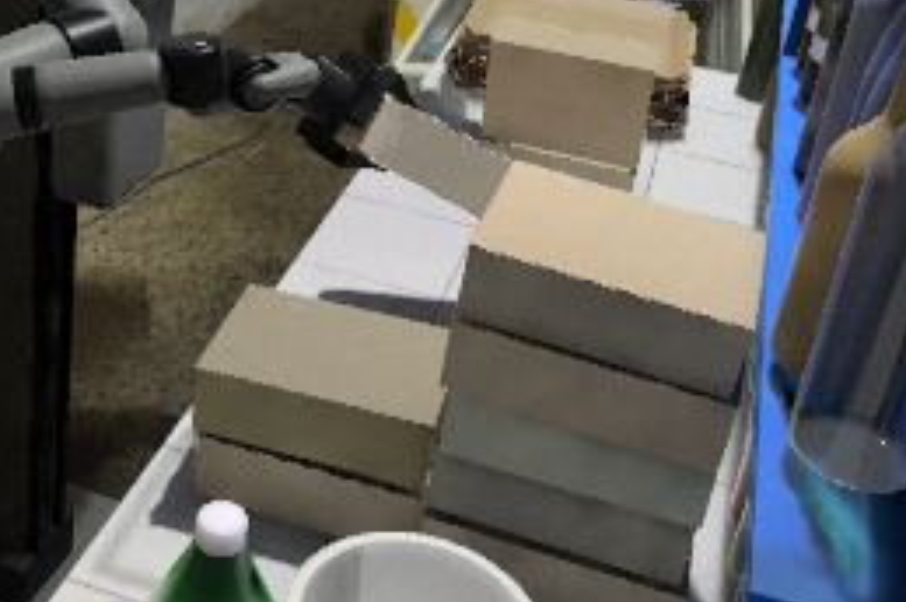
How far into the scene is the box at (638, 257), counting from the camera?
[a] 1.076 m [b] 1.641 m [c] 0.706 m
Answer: a
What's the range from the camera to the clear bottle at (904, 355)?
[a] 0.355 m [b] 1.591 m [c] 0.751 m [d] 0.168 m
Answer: c
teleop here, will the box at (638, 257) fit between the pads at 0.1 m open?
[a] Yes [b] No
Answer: b
